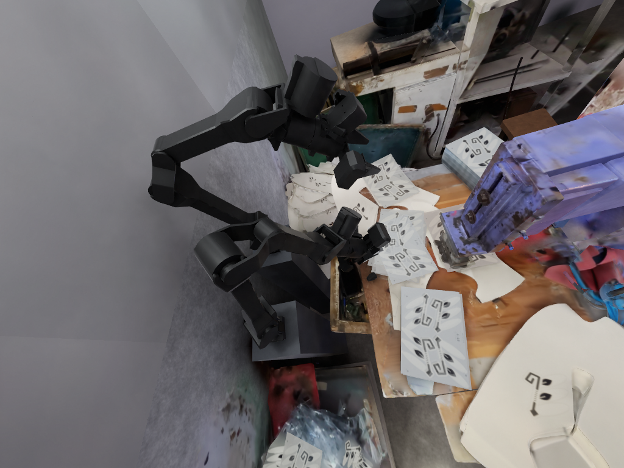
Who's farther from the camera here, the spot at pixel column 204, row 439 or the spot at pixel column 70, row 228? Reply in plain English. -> Of the pair the spot at pixel column 204, row 439 and the spot at pixel column 70, row 228, the one farther out is the spot at pixel column 204, row 439.
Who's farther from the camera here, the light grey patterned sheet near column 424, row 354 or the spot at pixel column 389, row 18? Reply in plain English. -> Of the pair the light grey patterned sheet near column 424, row 354 and the spot at pixel column 389, row 18, the one farther out is the spot at pixel column 389, row 18.
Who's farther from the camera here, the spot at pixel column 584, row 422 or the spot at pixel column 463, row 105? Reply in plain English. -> Of the pair the spot at pixel column 584, row 422 and the spot at pixel column 463, row 105, the one farther out is the spot at pixel column 463, row 105.
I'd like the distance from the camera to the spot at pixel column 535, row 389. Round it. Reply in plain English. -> The distance from the camera to the spot at pixel column 535, row 389 is 18 inches.
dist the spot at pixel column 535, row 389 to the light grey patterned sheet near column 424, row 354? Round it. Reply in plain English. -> Measured in 3D, the distance from the spot at pixel column 535, row 389 to the light grey patterned sheet near column 424, row 354 is 9 inches.
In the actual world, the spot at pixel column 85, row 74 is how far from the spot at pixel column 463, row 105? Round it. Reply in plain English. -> The spot at pixel column 85, row 74 and the spot at pixel column 463, row 105 are 87 inches apart.
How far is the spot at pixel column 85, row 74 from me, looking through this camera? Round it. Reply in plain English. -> From where the picture was taken, the spot at pixel column 85, row 74 is about 17 inches away.
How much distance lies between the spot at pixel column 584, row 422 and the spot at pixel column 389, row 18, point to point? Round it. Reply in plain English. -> In the real scene, the spot at pixel column 584, row 422 and the spot at pixel column 389, row 18 are separated by 74 inches, point to point.
